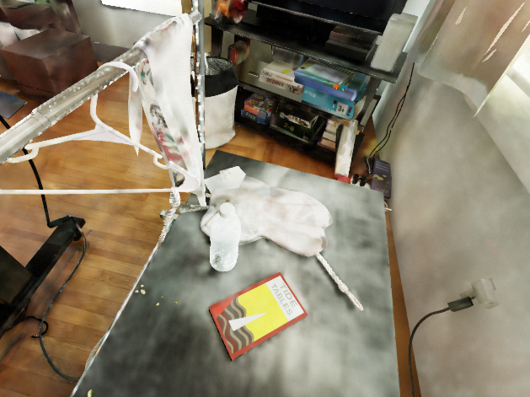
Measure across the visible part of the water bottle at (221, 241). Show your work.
True span ≈ 5.7 cm
Edges: (210, 241), (239, 241)
Apparent span = 239 - 210 = 29 px
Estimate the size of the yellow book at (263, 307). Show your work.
True span ≈ 17.9 cm
Edges: (219, 334), (292, 291)
Apparent span = √((292 - 219)² + (334 - 291)²) = 85 px
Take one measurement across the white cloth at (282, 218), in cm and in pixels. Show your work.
True span ≈ 31.8 cm
Edges: (209, 197), (324, 231)
Apparent span = √((324 - 209)² + (231 - 197)²) = 120 px
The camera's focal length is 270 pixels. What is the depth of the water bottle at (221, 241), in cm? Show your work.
Distance from the camera = focal length · true span / apparent span = 270 · 5.7 / 29 = 53.1 cm
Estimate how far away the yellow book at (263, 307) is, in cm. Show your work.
Distance from the camera = focal length · true span / apparent span = 270 · 17.9 / 85 = 56.9 cm
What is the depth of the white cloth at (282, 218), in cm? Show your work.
Distance from the camera = focal length · true span / apparent span = 270 · 31.8 / 120 = 71.5 cm
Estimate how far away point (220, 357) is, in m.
0.510
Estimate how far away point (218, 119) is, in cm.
151.2
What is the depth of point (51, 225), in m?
0.890
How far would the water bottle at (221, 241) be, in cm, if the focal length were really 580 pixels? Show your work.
Distance from the camera = focal length · true span / apparent span = 580 · 5.7 / 29 = 114.0 cm
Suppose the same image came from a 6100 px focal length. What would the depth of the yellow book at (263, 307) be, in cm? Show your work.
Distance from the camera = focal length · true span / apparent span = 6100 · 17.9 / 85 = 1284.6 cm
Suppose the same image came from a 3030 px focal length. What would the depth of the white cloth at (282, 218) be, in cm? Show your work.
Distance from the camera = focal length · true span / apparent span = 3030 · 31.8 / 120 = 803.0 cm
